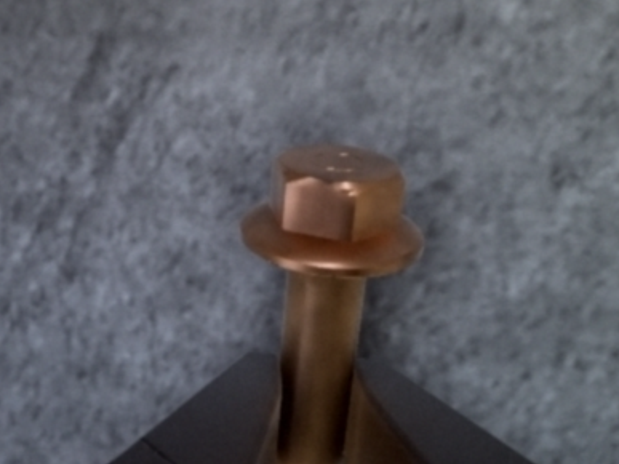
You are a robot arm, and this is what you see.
Tell me the distance from the camera to the surface at (571, 125).
1. 375 millimetres 2. 110 millimetres 3. 203 millimetres
2

Tell me the distance from the camera to the surface at (410, 375).
1. 120 millimetres 2. 229 millimetres
1

Tell me the distance from the camera to the surface at (363, 63).
1. 210 millimetres 2. 414 millimetres 3. 107 millimetres
3

